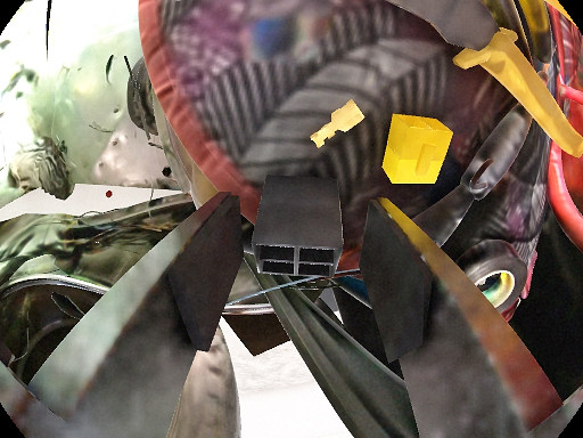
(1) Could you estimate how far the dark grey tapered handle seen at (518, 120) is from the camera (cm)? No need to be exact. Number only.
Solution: 6
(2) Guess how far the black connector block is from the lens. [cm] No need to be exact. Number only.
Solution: 7
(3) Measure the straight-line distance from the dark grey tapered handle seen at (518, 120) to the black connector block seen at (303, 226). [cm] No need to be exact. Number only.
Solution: 11
